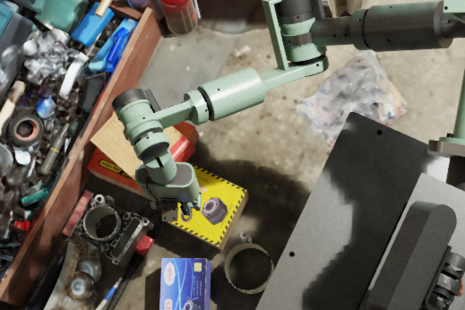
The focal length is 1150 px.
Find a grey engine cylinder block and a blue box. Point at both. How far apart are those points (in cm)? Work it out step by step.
Grey engine cylinder block: at (124, 247), depth ≈ 222.9 cm
Blue box: at (176, 289), depth ≈ 219.9 cm
Offset in the image plane ≈ 12.7 cm
Depth offset = 222.9 - 219.9 = 3.0 cm
Total distance = √(offset in the image plane² + depth offset²) = √(12.7² + 3.0²) = 13.0 cm
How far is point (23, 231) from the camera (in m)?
2.241
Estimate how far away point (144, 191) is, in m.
1.956
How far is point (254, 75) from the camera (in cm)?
184.9
